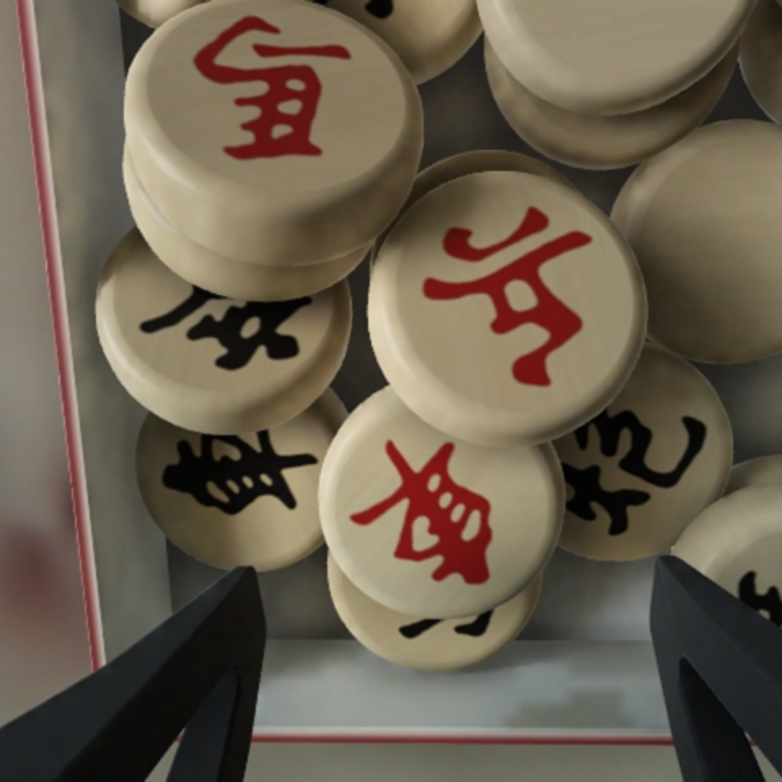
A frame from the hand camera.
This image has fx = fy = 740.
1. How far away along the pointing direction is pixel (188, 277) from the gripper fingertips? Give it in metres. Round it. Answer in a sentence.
The forward offset of pixel (188, 277) from the gripper's fingertips along the tool axis is 0.03 m.
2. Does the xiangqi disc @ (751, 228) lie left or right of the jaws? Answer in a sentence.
Horizontally, the xiangqi disc @ (751, 228) is offset from the gripper to the right.
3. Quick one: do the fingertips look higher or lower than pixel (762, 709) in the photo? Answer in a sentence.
The fingertips are higher in the photo.
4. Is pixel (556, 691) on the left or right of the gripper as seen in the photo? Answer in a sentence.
With respect to the fingers, pixel (556, 691) is located on the right.
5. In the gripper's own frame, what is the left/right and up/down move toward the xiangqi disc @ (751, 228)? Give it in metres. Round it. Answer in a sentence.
The in-plane displacement from the gripper axis to the xiangqi disc @ (751, 228) amounts to 0.05 m to the right and 0.04 m up.
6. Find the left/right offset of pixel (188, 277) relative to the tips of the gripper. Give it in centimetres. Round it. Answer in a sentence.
The horizontal offset in the image from the tool tip to pixel (188, 277) is 5 cm to the left.
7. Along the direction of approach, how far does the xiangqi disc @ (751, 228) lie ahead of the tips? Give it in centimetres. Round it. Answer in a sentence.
Depth-wise, along the approach, the xiangqi disc @ (751, 228) lies in front of the fingers by 5 cm.
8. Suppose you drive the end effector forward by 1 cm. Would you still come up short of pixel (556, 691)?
yep
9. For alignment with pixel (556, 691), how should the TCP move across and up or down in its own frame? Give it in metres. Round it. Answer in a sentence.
To line the gripper up with pixel (556, 691) in its own frame, it should move 0.02 m to the right and 0.05 m down.
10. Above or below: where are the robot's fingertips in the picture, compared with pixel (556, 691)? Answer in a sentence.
In the picture, the robot's fingertips are above pixel (556, 691).
